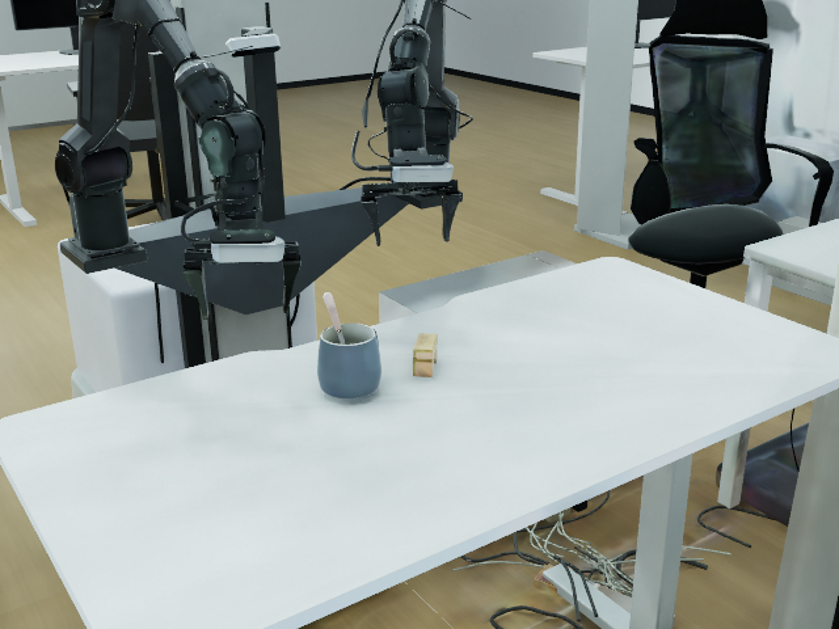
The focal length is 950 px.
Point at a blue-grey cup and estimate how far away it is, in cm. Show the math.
Position in the image: (337, 378)
Endpoints: (317, 361), (379, 361)
Size in pixels = 379 - 317 = 62 px
True size ≈ 8.9 cm
Distance from the camera = focal length · true size / size in pixels = 950 · 8.9 / 62 = 136.4 cm
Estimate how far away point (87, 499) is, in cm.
113.2
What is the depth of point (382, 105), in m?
1.413
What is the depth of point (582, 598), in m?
2.032
